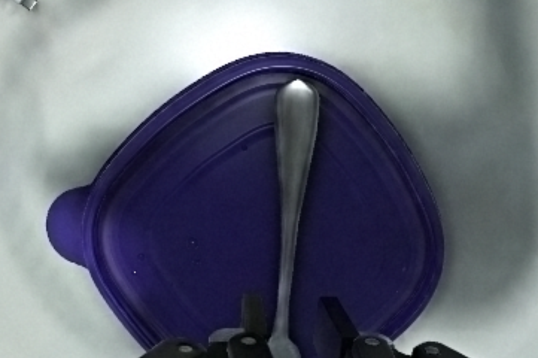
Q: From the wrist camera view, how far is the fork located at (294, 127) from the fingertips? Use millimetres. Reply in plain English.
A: Right now, the fork located at (294, 127) is 85 millimetres from the gripper tips.
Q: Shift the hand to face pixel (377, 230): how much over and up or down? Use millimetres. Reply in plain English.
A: In the wrist camera view, aligning the jaws with pixel (377, 230) takes a move of 52 millimetres to the right and 24 millimetres up.
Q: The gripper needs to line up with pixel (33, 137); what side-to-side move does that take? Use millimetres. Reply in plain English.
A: The left/right gap between the gripper fingers and pixel (33, 137) measures 123 millimetres to the left.
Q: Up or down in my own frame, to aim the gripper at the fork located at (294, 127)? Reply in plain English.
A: To aim directly at the fork located at (294, 127), the end effector must shift, in its own frame, up.
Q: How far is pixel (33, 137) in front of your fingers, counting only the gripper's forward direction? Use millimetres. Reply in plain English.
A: The approach-axis offset between the TCP and pixel (33, 137) is 52 millimetres.
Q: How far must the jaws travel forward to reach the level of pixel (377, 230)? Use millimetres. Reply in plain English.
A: Along the gripper's pointing direction, pixel (377, 230) lies ahead of the fingertips by 48 millimetres.
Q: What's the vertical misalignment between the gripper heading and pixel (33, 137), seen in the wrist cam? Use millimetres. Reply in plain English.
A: The gripper's vertical error to pixel (33, 137), expressed in its own frame, is 70 millimetres up.
